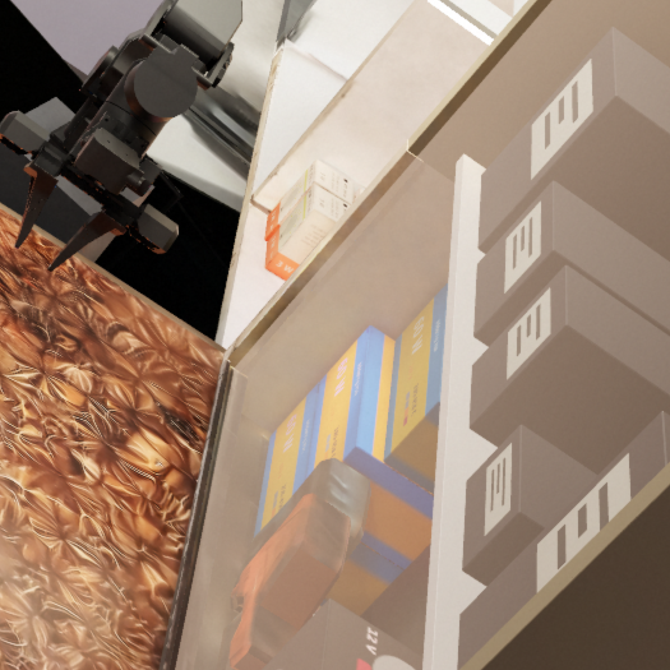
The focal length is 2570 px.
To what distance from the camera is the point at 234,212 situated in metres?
3.281

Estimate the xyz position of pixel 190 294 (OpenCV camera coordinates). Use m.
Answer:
(-0.185, -0.052, 3.302)

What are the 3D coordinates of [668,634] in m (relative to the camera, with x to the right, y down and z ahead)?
(0.198, 0.178, 1.522)

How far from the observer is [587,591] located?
1.510 meters

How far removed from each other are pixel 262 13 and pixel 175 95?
4.585 ft

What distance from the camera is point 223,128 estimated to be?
3.382 metres

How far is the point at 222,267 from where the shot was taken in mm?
3290

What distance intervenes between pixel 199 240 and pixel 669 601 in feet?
5.964

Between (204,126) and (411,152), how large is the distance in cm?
99.9

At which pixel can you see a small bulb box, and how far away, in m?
[301,186], 2.852 m

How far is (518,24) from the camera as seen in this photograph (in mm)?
2306

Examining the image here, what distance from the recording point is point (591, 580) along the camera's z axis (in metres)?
1.506

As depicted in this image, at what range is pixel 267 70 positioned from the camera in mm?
3516

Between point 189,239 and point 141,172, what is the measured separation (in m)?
0.988

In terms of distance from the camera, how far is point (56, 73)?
3085 millimetres
